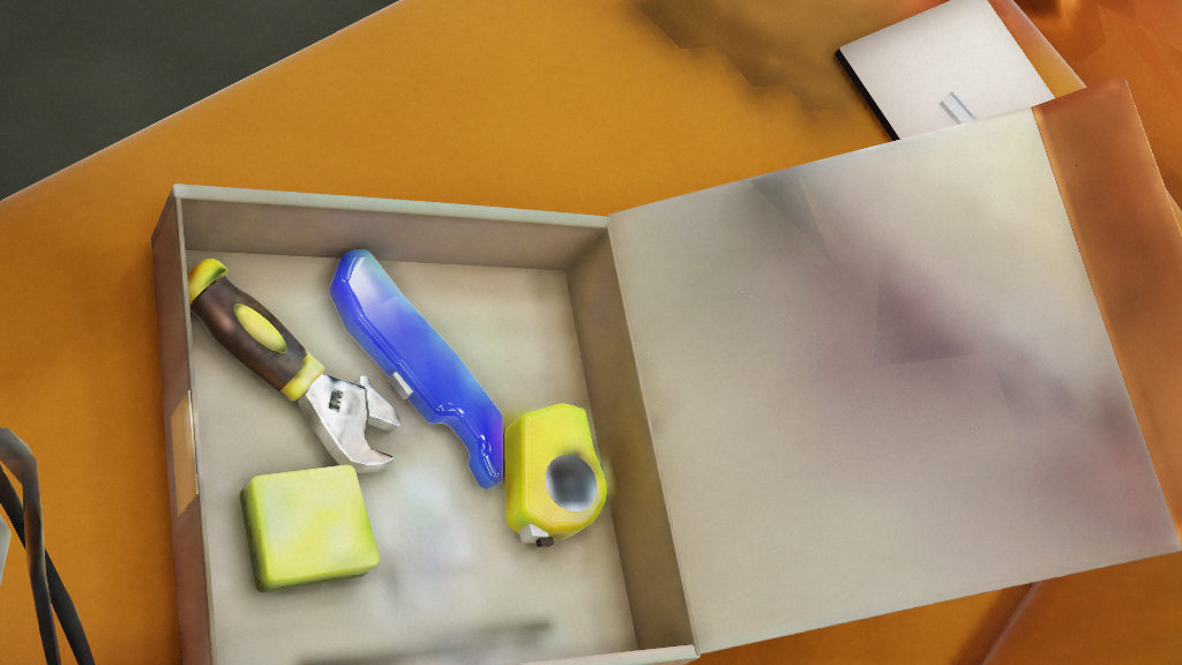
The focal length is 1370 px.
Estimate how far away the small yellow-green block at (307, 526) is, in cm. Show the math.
Real size ≈ 5.6 cm
Edges: (247, 536), (368, 516)
Size in pixels = √((368 - 247)² + (536 - 516)²) = 123 px
Distance from the camera = focal length × real size / size in pixels = 1370 × 5.6 / 123 = 62.4 cm
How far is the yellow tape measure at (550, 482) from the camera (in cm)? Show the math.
Real size ≈ 6.8 cm
Edges: (530, 412), (566, 537)
Size in pixels = √((566 - 530)² + (537 - 412)²) = 130 px
Distance from the camera = focal length × real size / size in pixels = 1370 × 6.8 / 130 = 71.7 cm
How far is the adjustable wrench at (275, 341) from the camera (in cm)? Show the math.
Real size ≈ 13.6 cm
Edges: (197, 263), (393, 460)
Size in pixels = √((393 - 197)² + (460 - 263)²) = 278 px
Distance from the camera = focal length × real size / size in pixels = 1370 × 13.6 / 278 = 67.0 cm
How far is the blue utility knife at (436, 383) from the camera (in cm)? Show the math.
Real size ≈ 13.2 cm
Edges: (337, 267), (503, 462)
Size in pixels = √((503 - 337)² + (462 - 267)²) = 256 px
Distance from the camera = focal length × real size / size in pixels = 1370 × 13.2 / 256 = 70.6 cm
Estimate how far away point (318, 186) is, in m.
0.751
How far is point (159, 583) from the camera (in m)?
0.618
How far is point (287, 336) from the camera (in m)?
0.674
